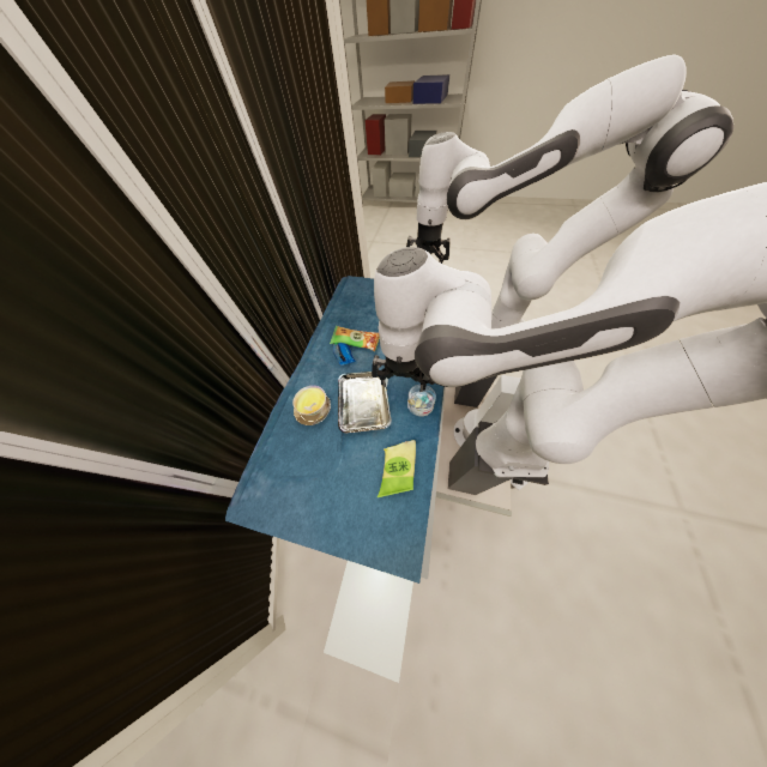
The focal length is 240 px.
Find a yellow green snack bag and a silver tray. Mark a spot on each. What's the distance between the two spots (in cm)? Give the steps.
Yellow green snack bag: pixel (394, 466), depth ≈ 76.2 cm
Silver tray: pixel (357, 399), depth ≈ 93.4 cm
Gap across the image ≈ 24.6 cm
Depth gap = 93.4 - 76.2 = 17.2 cm
Straight-line distance = sqrt(gap across the image^2 + depth gap^2) = sqrt(24.6^2 + 17.2^2) = 30.0 cm
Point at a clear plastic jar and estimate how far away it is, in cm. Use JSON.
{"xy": [415, 400], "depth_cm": 84.2}
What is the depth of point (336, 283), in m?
1.589
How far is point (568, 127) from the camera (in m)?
0.465
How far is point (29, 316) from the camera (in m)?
0.433
